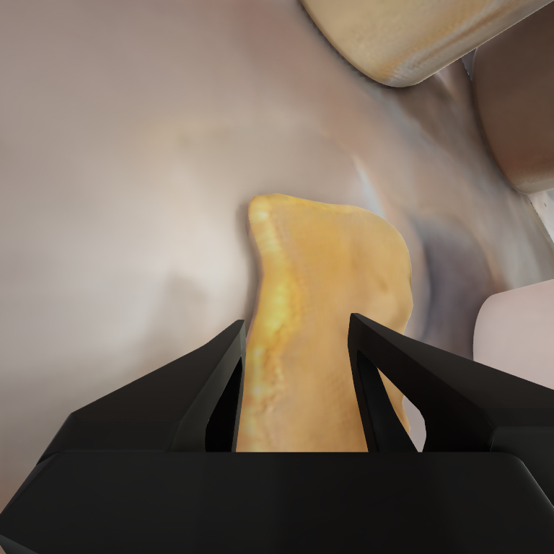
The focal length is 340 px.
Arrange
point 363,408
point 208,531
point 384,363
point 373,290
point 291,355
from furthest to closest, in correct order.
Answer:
1. point 373,290
2. point 291,355
3. point 363,408
4. point 384,363
5. point 208,531

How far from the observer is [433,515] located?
0.041 metres

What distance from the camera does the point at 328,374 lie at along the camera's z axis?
167 mm

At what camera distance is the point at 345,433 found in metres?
0.162

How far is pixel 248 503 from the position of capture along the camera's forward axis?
4.3 centimetres

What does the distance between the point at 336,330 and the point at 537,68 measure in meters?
0.324

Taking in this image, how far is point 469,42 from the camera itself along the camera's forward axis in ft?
0.735

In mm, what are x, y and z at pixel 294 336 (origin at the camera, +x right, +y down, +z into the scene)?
(8, 28, 157)

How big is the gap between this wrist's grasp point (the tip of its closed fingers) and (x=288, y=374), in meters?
0.034

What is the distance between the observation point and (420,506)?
4.2 cm

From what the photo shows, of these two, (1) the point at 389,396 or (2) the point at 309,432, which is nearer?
(2) the point at 309,432

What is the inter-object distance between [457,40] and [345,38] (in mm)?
72

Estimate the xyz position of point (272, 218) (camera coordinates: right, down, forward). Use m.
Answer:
(-0.002, -0.028, 0.163)

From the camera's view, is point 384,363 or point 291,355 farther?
point 291,355

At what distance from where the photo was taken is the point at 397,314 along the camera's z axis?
8.10 inches

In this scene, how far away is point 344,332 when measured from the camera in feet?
0.573

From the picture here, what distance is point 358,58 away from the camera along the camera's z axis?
0.768 ft

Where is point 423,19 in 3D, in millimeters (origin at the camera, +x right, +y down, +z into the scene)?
(87, -153, 202)

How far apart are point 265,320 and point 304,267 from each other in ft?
0.104

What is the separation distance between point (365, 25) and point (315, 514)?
257 millimetres

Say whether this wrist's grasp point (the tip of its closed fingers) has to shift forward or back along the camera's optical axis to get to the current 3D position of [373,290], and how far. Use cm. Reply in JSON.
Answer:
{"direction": "forward", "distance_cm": 6.4}

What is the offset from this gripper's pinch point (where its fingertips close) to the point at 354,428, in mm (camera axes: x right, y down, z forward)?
(30, 53, 36)

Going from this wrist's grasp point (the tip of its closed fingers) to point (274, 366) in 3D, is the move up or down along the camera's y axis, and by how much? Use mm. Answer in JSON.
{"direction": "down", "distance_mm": 20}

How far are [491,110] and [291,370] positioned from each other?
350 mm

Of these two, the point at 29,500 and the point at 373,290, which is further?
the point at 373,290

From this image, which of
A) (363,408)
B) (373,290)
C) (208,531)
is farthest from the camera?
(373,290)

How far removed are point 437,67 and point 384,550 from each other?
0.303 m
